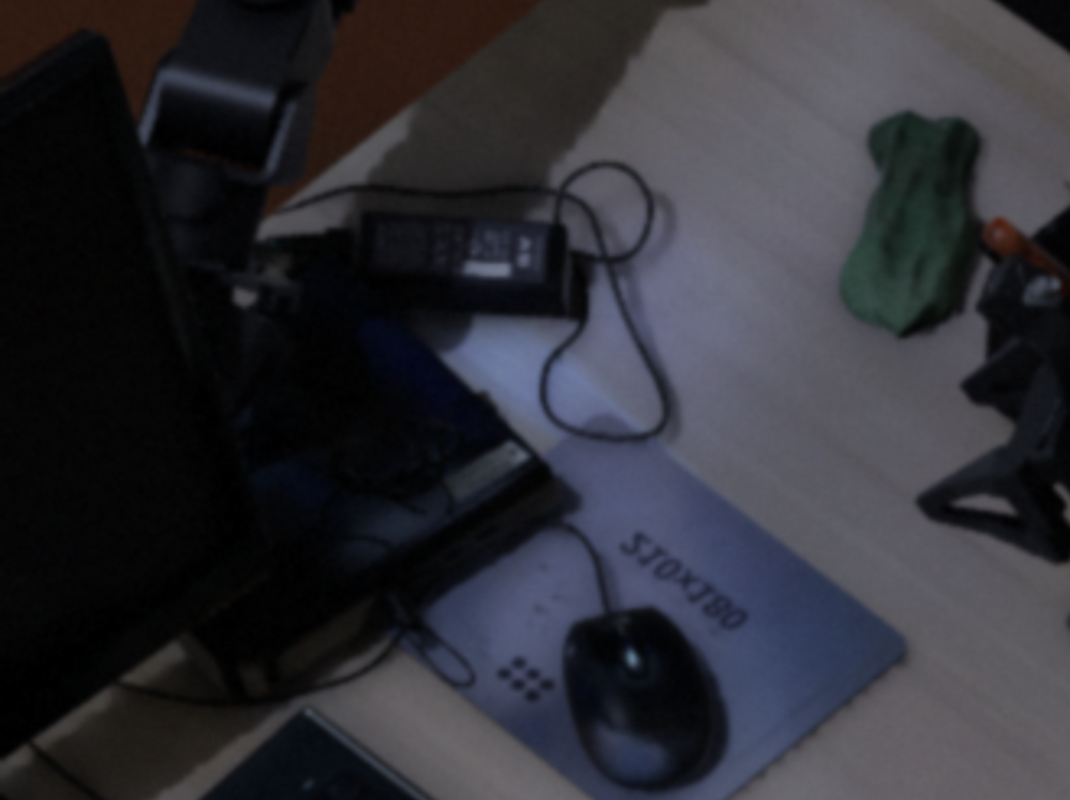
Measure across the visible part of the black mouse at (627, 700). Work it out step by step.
Actual span ≈ 6.7 cm
Edges: (572, 716), (705, 679)
Span in pixels = √((705 − 572)² + (716 − 679)²) = 138 px
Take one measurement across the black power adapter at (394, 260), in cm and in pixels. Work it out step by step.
Actual span ≈ 15.3 cm
Edges: (276, 252), (571, 272)
Span in pixels = √((571 − 276)² + (272 − 252)²) = 296 px
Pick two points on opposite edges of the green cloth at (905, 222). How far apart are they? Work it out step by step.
Actual span ≈ 5.8 cm
Edges: (865, 214), (975, 236)
Span in pixels = √((975 − 865)² + (236 − 214)²) = 112 px
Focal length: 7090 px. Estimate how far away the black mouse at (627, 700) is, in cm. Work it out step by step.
Distance = focal length × actual span ÷ span in pixels = 7090 × 6.7 ÷ 138 = 344.2 cm
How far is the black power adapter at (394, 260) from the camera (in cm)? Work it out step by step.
Distance = focal length × actual span ÷ span in pixels = 7090 × 15.3 ÷ 296 = 366.5 cm
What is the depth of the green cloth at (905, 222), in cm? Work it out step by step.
Distance = focal length × actual span ÷ span in pixels = 7090 × 5.8 ÷ 112 = 367.2 cm
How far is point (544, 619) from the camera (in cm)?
351.3
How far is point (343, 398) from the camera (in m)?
3.554
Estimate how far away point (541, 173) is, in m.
3.697
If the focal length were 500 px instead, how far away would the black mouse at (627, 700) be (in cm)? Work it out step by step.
Distance = focal length × actual span ÷ span in pixels = 500 × 6.7 ÷ 138 = 24.3 cm
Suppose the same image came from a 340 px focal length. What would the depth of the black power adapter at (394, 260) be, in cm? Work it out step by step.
Distance = focal length × actual span ÷ span in pixels = 340 × 15.3 ÷ 296 = 17.6 cm
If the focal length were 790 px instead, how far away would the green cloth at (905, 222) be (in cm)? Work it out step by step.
Distance = focal length × actual span ÷ span in pixels = 790 × 5.8 ÷ 112 = 40.9 cm
